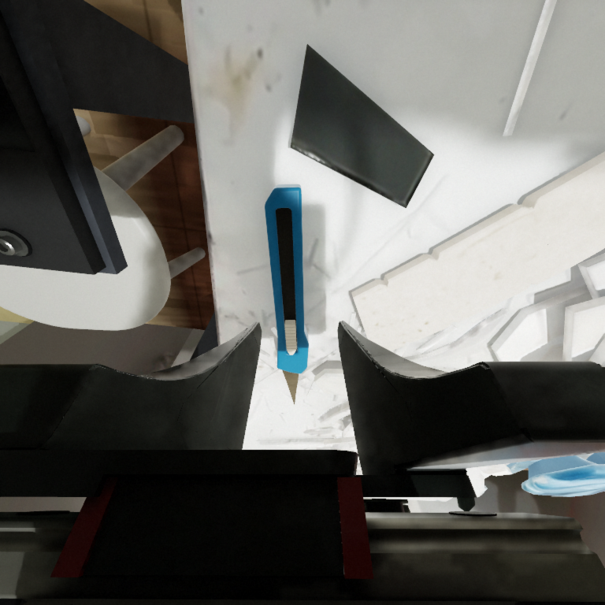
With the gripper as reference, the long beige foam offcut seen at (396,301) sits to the right.
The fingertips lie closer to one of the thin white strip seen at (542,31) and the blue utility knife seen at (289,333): the blue utility knife.
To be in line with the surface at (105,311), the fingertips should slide 305 mm left.
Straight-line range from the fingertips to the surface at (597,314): 194 mm.
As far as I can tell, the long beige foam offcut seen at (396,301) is 163 mm from the camera.
